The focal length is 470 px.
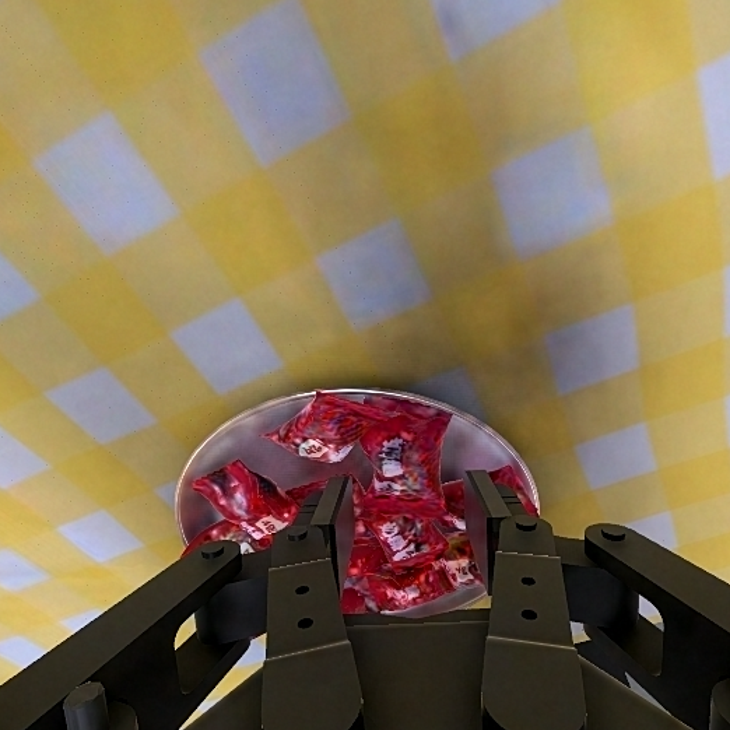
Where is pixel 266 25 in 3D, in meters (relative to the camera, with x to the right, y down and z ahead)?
(-0.022, -0.079, 0.111)

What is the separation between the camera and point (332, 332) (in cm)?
15.3

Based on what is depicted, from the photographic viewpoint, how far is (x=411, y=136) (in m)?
0.122

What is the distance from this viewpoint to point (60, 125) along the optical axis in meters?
0.125

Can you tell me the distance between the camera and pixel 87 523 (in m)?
0.207

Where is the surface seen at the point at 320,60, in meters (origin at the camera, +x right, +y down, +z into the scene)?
(-0.010, -0.073, 0.114)

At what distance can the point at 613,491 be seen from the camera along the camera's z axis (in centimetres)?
18.7

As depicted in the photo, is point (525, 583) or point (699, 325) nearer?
point (525, 583)

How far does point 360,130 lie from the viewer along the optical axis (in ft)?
0.399

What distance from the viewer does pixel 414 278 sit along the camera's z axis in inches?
5.59

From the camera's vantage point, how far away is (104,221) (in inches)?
5.40

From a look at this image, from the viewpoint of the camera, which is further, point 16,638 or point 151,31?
point 16,638

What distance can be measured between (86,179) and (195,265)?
3.4 centimetres

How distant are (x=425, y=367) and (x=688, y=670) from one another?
10.3 cm

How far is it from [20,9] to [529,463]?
0.652 feet

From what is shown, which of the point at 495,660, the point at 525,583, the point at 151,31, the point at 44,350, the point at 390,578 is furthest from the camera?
the point at 390,578

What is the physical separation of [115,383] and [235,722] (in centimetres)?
13.1

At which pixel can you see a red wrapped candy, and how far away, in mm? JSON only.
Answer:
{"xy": [238, 487], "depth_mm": 165}
